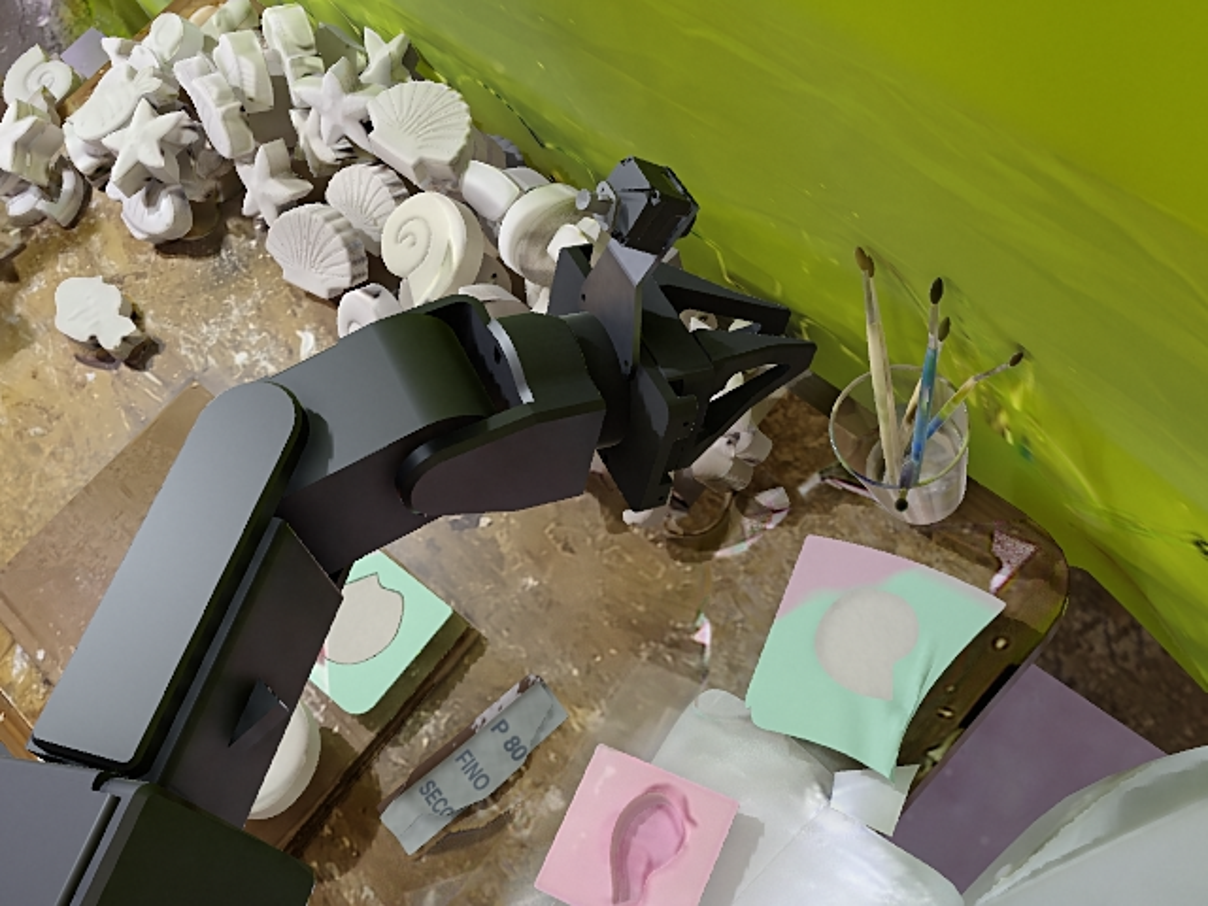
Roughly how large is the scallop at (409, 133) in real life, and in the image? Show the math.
Real size ≈ 6.7 cm
Edges: (368, 137), (473, 127)
Size in the image = √((473 - 368)² + (137 - 127)²) = 105 px
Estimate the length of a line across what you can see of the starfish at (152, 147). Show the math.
Real size ≈ 6.9 cm
Edges: (116, 186), (186, 113)
Size in the image = √((186 - 116)² + (186 - 113)²) = 101 px
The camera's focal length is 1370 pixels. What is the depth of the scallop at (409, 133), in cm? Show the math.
Distance = focal length × real size / size in the image = 1370 × 6.7 / 105 = 87.4 cm
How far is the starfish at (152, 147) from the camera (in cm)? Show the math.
Distance = focal length × real size / size in the image = 1370 × 6.9 / 101 = 93.6 cm
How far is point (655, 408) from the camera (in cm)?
53.3
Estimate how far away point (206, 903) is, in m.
0.422
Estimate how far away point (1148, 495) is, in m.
0.664
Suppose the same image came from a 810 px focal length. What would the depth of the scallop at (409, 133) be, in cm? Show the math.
Distance = focal length × real size / size in the image = 810 × 6.7 / 105 = 51.7 cm
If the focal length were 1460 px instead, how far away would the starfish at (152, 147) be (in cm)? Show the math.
Distance = focal length × real size / size in the image = 1460 × 6.9 / 101 = 99.7 cm
